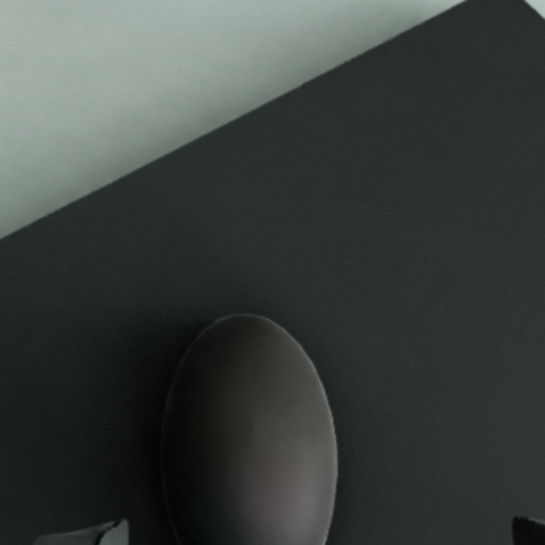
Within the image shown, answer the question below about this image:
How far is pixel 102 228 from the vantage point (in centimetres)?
37.1

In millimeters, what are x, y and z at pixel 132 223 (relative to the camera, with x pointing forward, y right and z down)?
(372, -56, -19)

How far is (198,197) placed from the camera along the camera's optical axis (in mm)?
379

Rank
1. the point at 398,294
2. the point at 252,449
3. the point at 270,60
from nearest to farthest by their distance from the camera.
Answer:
the point at 252,449 < the point at 398,294 < the point at 270,60

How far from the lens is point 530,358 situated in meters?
0.352

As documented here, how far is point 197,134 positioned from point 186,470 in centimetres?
18.1

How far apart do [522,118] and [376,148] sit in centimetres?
6.3

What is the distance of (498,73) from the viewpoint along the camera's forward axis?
1.352 feet

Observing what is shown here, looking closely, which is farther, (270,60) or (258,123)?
(270,60)

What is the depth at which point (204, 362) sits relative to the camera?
0.317m

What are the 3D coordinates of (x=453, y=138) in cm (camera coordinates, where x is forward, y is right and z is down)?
(39.6, 7.4, -5.5)

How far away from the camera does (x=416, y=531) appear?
322 millimetres

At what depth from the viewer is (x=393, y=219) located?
0.377m

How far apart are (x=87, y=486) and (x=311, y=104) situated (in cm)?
18.3

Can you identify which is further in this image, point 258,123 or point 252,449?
point 258,123

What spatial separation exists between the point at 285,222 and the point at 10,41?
18.7 cm

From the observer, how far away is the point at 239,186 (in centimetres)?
38.2

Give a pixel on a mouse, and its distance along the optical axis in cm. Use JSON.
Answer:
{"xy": [248, 443], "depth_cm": 29.9}
